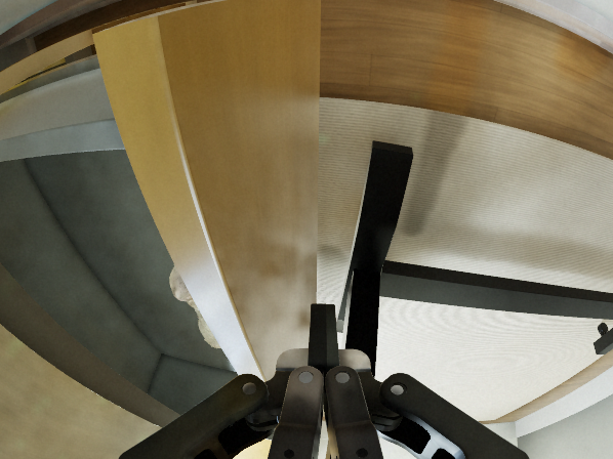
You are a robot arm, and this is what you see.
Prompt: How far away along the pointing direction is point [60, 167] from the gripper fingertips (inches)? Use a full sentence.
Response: The forward distance from the fingertips along the approach axis to point [60, 167] is 7.8in.

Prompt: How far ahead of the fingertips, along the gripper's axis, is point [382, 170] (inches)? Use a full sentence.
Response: Depth-wise, along the approach, point [382, 170] lies in front of the fingers by 14.6in.

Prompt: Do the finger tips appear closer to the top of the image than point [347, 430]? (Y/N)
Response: Y.

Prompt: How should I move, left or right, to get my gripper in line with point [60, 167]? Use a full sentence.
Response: In the photo, point [60, 167] is found to the left of the gripper.

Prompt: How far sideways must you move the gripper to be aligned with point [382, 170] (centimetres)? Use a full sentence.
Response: Taken left-right from the claw, point [382, 170] is located 10.0cm right.

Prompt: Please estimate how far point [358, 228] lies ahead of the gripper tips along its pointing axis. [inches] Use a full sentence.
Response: The gripper's remaining advance to be level with point [358, 228] is 15.4in.

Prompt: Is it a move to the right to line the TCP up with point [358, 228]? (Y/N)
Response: Y

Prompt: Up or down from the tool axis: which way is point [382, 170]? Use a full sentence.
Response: In the gripper's own frame, pointing straight at point [382, 170] requires the gripper to move down.

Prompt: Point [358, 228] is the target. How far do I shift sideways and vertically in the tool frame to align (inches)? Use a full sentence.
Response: In the gripper's frame, pointing the fingers straight at point [358, 228] calls for a shift of 2.7in right and 5.6in down.

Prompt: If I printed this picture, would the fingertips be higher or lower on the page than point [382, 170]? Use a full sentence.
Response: The fingertips are lower in the picture.

